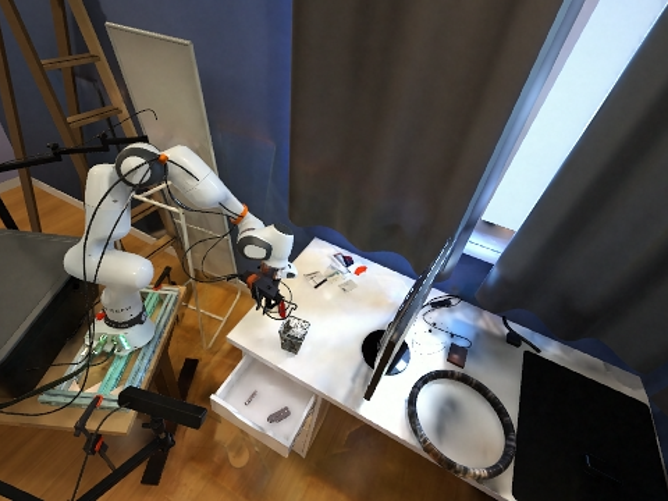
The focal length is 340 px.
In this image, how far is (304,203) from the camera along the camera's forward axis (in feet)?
5.228

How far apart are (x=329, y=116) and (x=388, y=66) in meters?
0.311

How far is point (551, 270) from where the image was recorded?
1357 mm

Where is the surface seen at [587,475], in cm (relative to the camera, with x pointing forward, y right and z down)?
(115.6, 80.2, 71.7)

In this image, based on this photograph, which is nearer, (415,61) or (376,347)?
(415,61)

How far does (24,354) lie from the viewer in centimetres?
95.1

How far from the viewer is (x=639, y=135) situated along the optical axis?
0.974 m

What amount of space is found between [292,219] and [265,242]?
61.7cm

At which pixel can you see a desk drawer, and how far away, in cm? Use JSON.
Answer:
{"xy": [291, 393], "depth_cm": 132.3}

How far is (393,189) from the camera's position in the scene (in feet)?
4.614

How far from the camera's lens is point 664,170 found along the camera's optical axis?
105.3 cm

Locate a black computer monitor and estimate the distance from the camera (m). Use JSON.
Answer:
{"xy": [383, 358], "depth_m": 0.945}

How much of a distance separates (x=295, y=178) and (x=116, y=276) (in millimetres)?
846

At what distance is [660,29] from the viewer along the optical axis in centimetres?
85.6

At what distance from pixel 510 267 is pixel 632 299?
0.413 metres

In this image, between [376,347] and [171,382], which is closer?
[376,347]

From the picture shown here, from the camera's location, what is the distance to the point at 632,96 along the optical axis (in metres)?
0.926

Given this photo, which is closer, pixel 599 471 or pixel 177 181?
pixel 177 181

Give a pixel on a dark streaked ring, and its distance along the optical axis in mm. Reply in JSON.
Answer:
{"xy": [478, 386], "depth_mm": 1296}

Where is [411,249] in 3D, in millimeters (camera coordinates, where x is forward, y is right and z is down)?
(1561, 337, -4)
